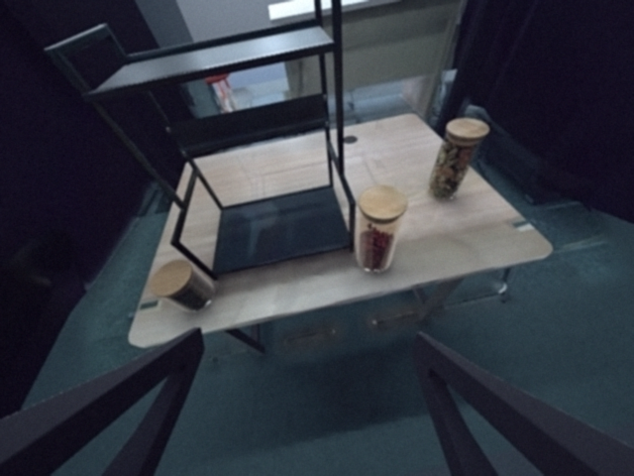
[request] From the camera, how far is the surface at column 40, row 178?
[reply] roughly 40.0 in
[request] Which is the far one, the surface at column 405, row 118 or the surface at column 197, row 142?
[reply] the surface at column 405, row 118
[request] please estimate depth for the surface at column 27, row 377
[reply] roughly 35.8 in
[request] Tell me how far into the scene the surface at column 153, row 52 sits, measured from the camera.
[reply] roughly 12.5 in
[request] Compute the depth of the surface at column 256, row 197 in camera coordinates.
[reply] roughly 23.3 in
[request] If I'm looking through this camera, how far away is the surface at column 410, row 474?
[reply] roughly 25.6 in
